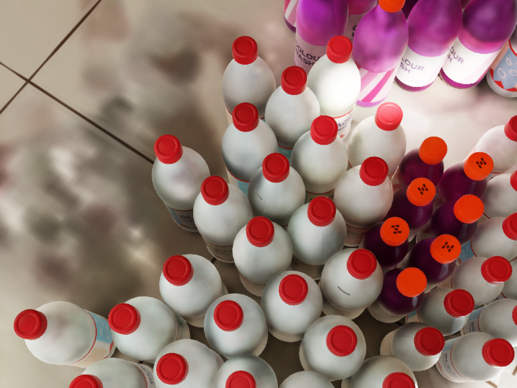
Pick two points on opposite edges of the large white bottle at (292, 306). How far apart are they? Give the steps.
Physical size ≈ 6.5 cm
Endpoints: (265, 286), (313, 322)
Size in the image = √((313 - 265)² + (322 - 286)²) = 60 px
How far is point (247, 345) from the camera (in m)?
0.62
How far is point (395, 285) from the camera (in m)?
0.65
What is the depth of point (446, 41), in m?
0.75
